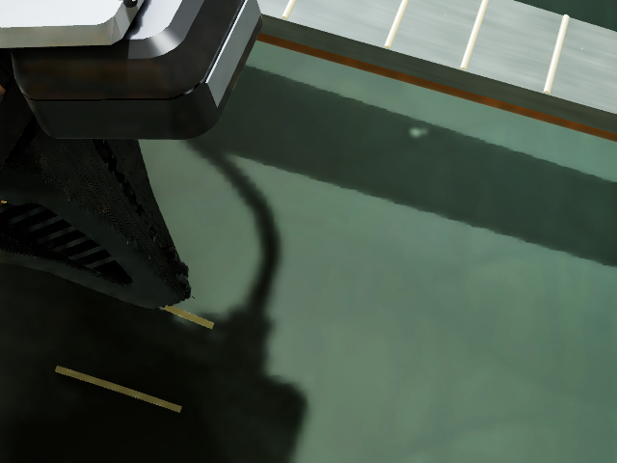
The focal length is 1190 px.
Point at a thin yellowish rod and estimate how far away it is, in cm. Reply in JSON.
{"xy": [135, 394], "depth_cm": 33.3}
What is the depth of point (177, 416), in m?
0.33
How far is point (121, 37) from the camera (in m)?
0.22
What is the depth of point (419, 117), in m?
0.41
